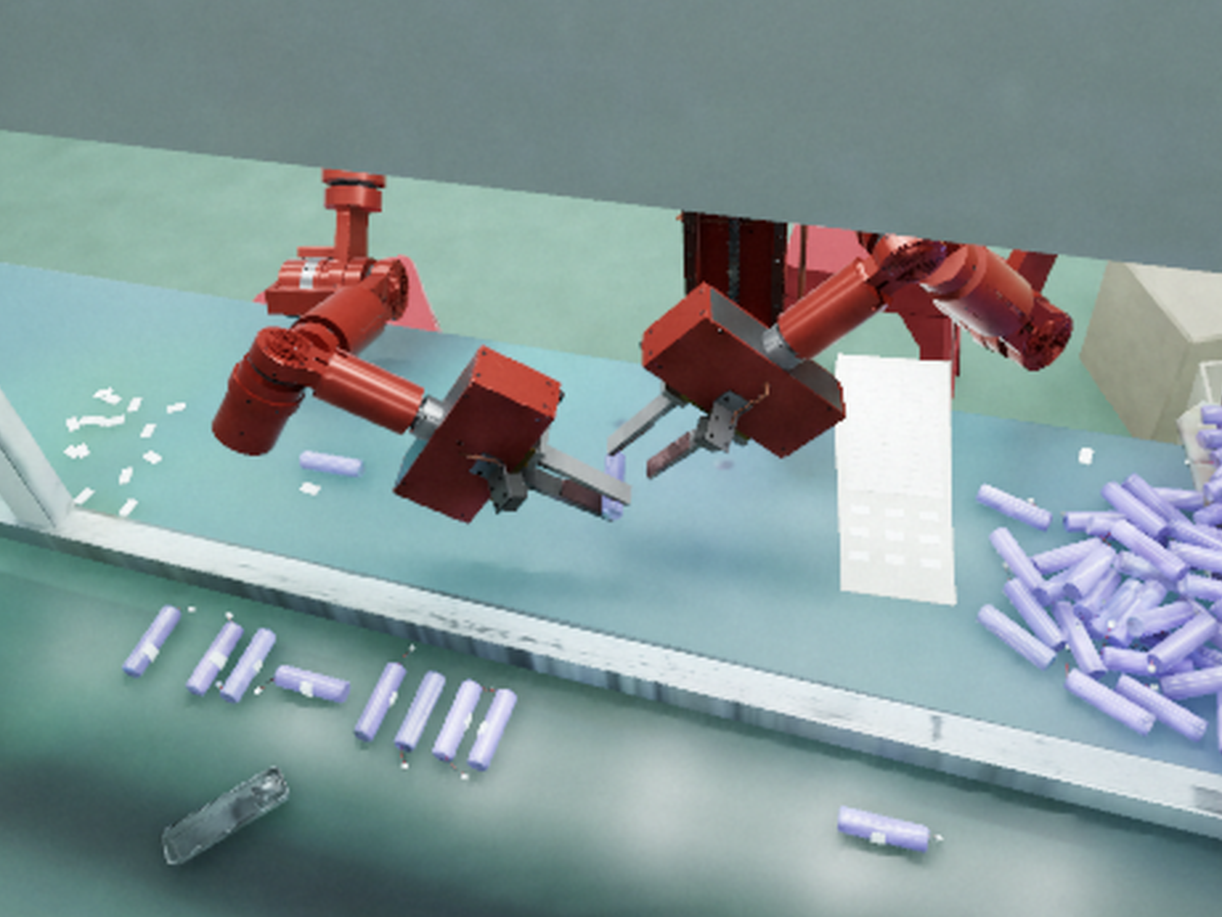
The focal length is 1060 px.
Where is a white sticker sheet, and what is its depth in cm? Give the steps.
Position in the image: (894, 430)
Endpoints: (838, 481), (951, 477)
Size in the image = √((951 - 838)² + (481 - 477)²) = 113 px
Physical size ≈ 11.0 cm
Depth = focal length · physical size / size in the image = 1060 · 11.0 / 113 = 103.2 cm
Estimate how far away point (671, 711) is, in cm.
91.3
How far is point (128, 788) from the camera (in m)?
0.896
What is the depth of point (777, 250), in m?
1.416
